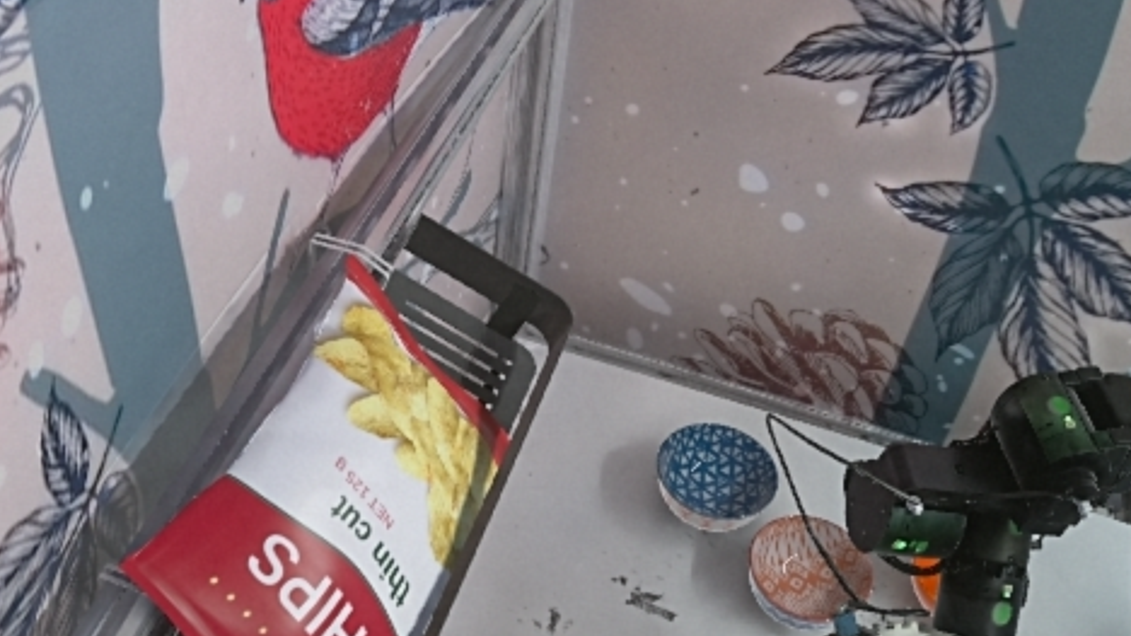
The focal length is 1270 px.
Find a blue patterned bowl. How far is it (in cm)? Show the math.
Pixel: (702, 458)
Edge pixels: (660, 477), (777, 477)
Size in the image = 777 - 660 = 117 px
Actual size ≈ 11.1 cm
Depth = focal length * actual size / size in the image = 1270 * 11.1 / 117 = 120.5 cm
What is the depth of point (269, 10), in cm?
67.5
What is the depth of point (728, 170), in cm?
118.0
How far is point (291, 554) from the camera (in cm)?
62.1
